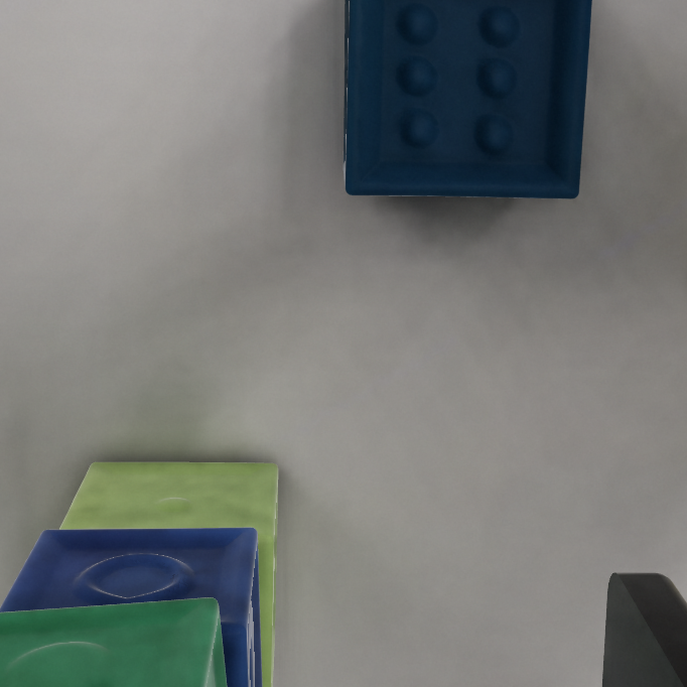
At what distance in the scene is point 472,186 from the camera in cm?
28.1

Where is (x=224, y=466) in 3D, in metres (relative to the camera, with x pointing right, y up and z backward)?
(-0.034, -0.035, -0.349)

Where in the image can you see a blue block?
(465, 107)

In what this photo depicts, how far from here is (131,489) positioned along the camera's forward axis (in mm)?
333

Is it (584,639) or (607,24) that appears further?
(584,639)

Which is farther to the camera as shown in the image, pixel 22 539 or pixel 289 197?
pixel 22 539

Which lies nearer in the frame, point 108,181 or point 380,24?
point 380,24

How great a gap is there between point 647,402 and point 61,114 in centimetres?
18.3

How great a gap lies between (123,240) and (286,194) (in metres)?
0.047

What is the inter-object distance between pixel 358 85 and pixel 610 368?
0.404 ft

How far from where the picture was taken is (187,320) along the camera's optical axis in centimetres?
34.3

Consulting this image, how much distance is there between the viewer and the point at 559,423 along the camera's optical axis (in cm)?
35.4

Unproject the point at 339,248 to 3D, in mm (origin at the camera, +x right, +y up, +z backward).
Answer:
(-1, 26, -339)

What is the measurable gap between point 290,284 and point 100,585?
0.106 m

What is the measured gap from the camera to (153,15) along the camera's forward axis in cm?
32.1

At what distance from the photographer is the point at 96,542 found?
0.293m

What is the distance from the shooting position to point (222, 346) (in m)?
0.345

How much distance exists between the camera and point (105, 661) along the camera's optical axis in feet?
0.731
